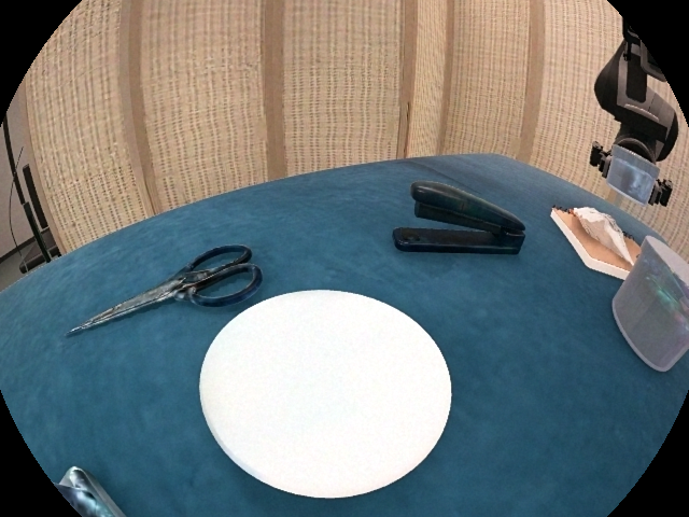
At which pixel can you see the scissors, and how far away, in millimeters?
(160, 294), 138 millimeters

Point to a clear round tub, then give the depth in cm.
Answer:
(622, 304), 11.4 cm

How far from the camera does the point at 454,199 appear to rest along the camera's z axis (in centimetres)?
17.2

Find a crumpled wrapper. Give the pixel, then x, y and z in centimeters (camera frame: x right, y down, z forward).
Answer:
(595, 223), at (29.5, -4.1, 19.2)

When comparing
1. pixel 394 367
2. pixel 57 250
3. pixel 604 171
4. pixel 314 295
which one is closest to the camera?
pixel 394 367

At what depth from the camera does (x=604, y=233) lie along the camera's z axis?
0.192m

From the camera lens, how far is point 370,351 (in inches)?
2.81

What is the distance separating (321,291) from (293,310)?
0.045ft

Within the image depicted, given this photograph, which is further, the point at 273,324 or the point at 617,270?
the point at 617,270

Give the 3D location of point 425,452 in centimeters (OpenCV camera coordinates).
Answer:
(2.0, 4.7, 4.7)

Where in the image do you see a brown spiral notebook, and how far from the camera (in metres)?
(585, 243), 0.201 metres

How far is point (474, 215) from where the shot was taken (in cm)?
18.1

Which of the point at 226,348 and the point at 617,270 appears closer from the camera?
the point at 226,348

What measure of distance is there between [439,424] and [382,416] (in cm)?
1.5

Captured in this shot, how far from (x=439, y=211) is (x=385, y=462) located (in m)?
0.176

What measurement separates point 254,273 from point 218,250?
1.89 inches

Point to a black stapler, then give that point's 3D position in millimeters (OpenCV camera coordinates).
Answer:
[445,204], at (74, -40, 173)

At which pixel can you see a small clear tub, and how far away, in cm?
(616, 178), 13.6 cm

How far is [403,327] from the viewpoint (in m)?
0.079

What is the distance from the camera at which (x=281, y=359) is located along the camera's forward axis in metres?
0.068

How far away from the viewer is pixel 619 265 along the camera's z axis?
0.547 feet

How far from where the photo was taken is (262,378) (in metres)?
0.062

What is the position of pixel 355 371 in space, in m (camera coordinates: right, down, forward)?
(0.003, 0.031, 0.066)
